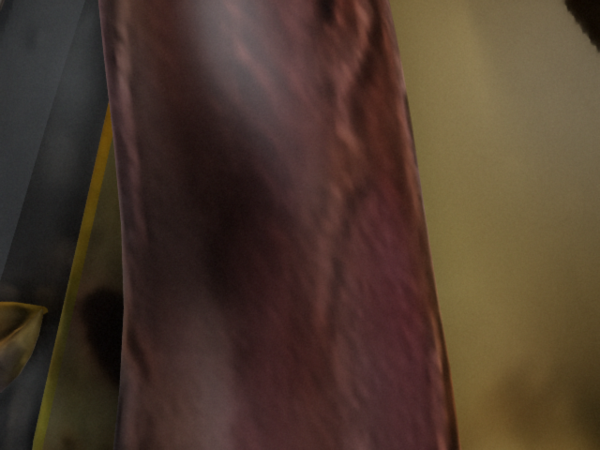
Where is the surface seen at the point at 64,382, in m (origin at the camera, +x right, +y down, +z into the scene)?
(-0.051, 0.034, 0.150)

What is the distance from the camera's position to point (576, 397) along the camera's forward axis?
0.140 m

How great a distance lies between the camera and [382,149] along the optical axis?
8.5 cm

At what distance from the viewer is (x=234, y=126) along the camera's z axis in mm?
79

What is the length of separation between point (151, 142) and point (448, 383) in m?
0.050

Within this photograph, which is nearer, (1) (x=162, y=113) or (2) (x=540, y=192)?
(1) (x=162, y=113)

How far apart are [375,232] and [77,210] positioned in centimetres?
9.8

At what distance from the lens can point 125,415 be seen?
0.289 ft

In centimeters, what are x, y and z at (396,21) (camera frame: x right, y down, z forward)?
(1.9, -4.0, 13.6)

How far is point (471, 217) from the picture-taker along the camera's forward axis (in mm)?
138

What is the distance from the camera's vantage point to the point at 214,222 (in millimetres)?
81

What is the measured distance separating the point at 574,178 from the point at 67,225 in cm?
11.2

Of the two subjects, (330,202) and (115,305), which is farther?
(115,305)

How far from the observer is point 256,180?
3.17 inches

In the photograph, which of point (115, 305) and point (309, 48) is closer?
point (309, 48)

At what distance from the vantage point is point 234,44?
0.078 metres

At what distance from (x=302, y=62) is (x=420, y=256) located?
2.9 cm

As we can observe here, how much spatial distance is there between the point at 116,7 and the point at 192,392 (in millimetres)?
47

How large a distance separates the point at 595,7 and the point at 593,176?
0.032 metres

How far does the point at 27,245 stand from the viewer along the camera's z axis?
0.535 ft

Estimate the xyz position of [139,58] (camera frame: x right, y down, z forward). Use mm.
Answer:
(-18, -19, 77)
